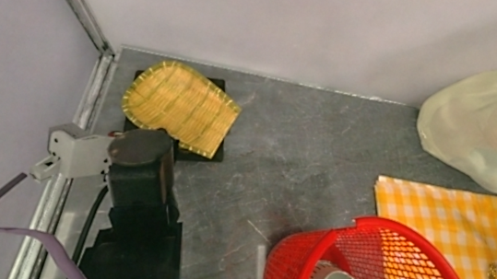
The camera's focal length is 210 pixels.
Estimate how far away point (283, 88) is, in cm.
59.3
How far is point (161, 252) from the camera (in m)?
0.190
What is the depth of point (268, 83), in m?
0.589
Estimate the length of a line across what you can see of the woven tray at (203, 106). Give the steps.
Actual size ≈ 20.9 cm
Edges: (136, 79), (224, 134)
Size in the image = √((224 − 136)² + (134 − 79)²) = 104 px
